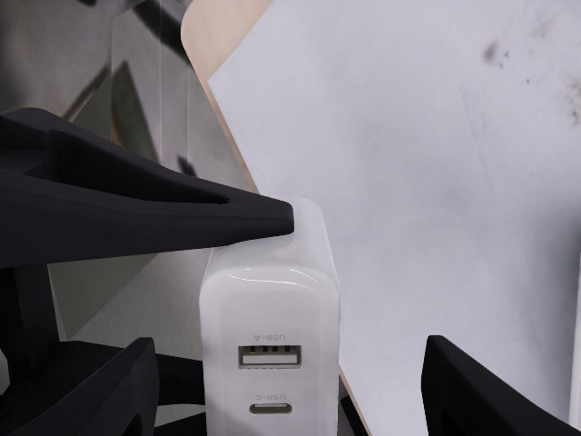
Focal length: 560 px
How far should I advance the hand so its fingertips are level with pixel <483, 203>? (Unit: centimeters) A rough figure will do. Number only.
13
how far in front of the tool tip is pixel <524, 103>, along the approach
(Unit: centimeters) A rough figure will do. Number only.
15
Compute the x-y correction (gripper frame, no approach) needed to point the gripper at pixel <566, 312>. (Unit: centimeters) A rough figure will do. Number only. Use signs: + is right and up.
[11, -6]
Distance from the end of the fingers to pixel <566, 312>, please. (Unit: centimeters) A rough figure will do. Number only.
15
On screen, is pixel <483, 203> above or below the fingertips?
Above.
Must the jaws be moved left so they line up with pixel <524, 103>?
No.
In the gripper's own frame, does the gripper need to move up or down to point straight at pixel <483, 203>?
down
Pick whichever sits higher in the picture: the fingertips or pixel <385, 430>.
The fingertips.
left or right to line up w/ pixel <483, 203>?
right
